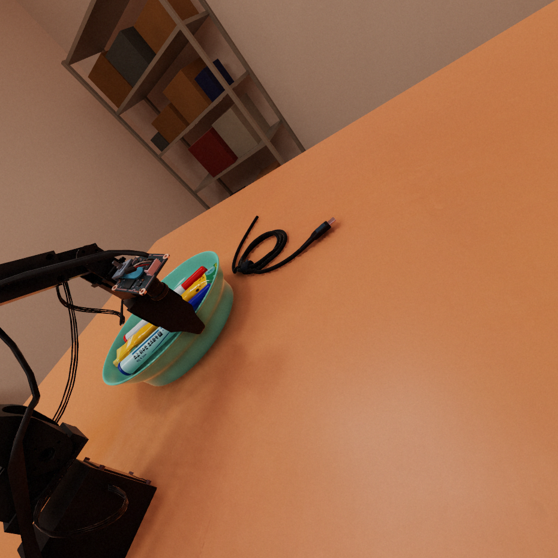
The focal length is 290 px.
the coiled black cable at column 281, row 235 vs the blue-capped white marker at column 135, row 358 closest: the blue-capped white marker
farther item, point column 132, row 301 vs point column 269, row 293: point column 269, row 293
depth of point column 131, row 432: 30.7 centimeters
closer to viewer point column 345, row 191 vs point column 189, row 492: point column 189, row 492
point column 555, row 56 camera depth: 25.8 centimeters
